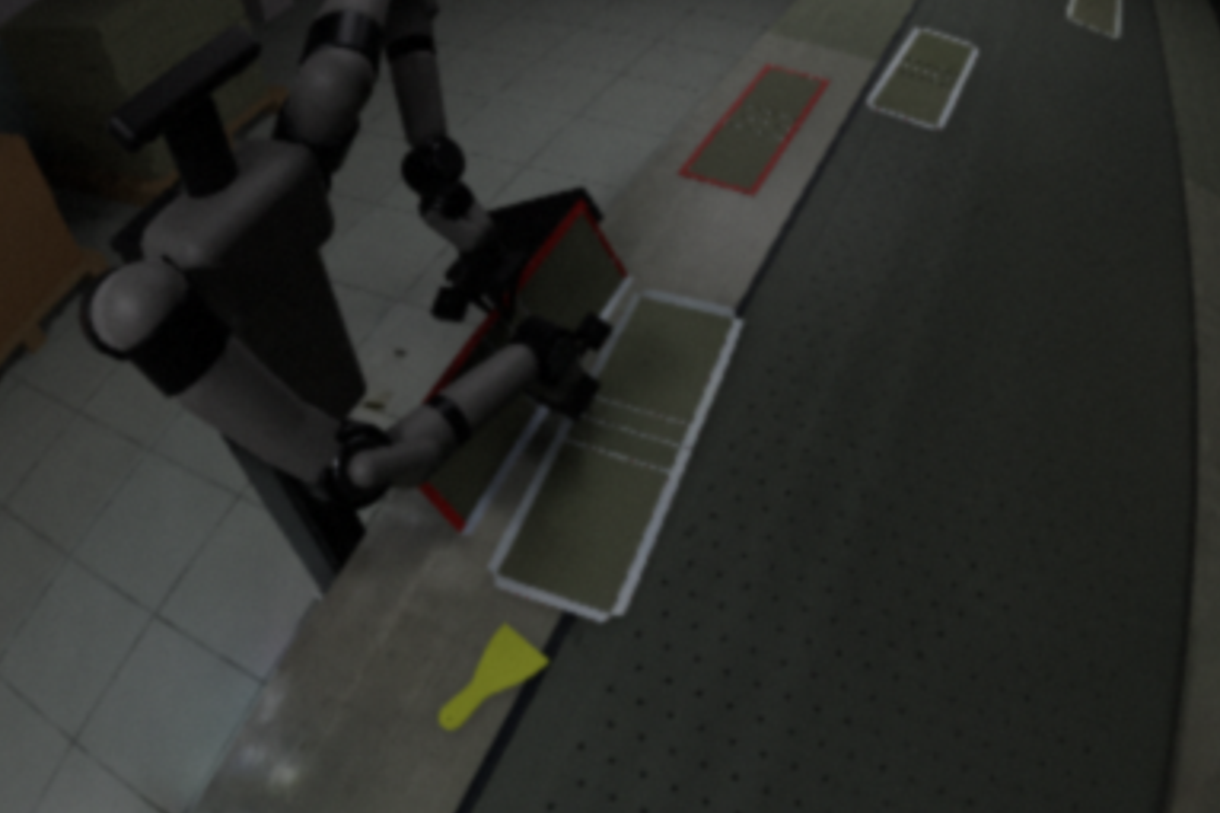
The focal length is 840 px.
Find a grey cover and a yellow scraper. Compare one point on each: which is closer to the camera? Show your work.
Grey cover: pixel (645, 451), depth: about 117.9 cm
Yellow scraper: pixel (523, 661), depth: about 101.3 cm
Depths: 101.3 < 117.9
Answer: yellow scraper
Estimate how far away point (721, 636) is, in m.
1.044
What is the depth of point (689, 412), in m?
1.221
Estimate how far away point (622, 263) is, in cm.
139.3
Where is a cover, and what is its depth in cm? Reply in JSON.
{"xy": [782, 116], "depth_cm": 167.0}
